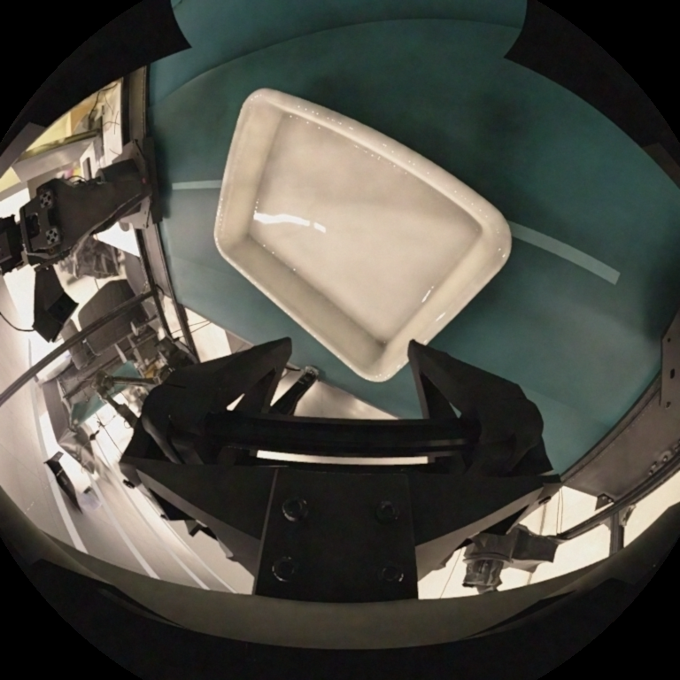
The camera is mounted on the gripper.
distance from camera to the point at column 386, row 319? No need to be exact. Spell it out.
thirty centimetres
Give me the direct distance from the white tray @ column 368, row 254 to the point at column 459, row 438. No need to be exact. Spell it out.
twenty-two centimetres
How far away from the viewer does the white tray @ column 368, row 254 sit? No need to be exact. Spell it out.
twenty-seven centimetres
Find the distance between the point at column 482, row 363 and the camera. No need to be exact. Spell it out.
twenty-six centimetres
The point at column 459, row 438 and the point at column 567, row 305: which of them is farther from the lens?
the point at column 567, row 305
